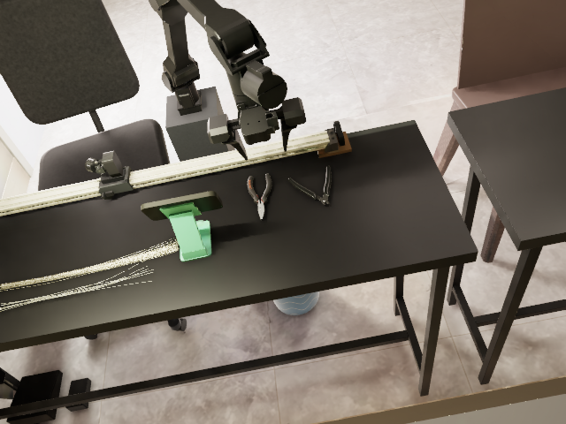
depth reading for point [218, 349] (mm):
1760
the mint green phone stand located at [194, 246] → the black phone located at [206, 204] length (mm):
93
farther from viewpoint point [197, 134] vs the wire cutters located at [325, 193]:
point [197, 134]
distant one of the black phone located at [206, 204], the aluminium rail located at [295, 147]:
aluminium rail
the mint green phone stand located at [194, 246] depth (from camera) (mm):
997
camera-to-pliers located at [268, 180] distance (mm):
1114
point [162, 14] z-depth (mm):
1004
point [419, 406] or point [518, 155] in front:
point [518, 155]
